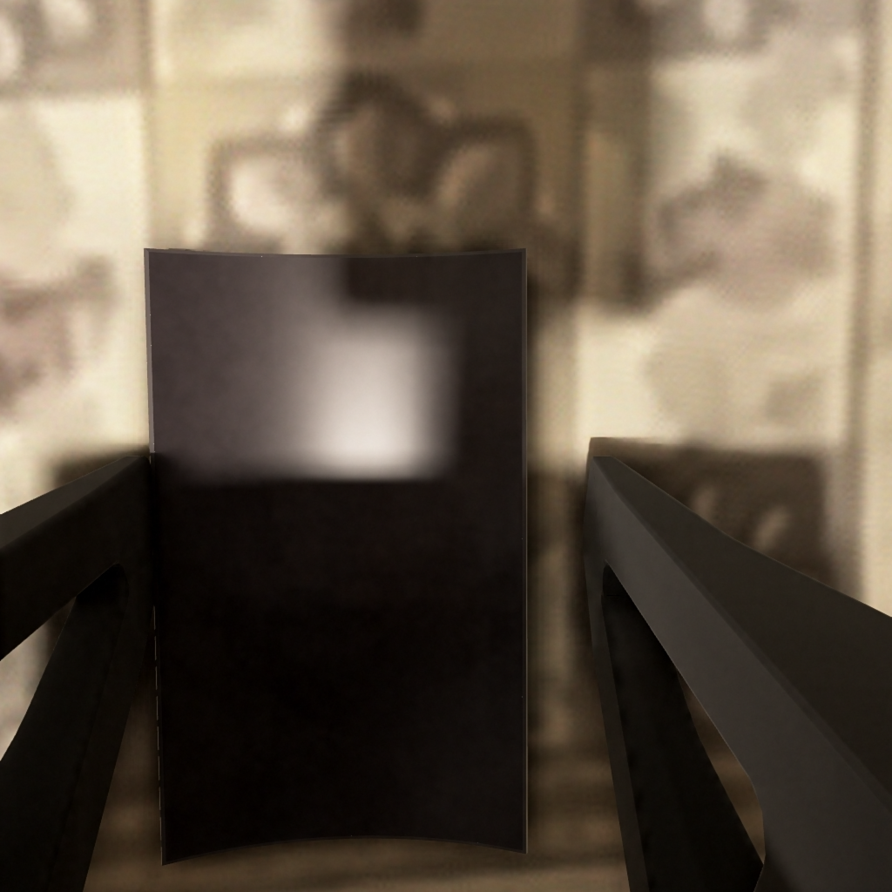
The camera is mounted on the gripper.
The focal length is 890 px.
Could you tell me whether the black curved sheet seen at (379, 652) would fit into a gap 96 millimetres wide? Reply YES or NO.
YES

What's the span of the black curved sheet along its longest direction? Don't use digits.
eighty-one millimetres

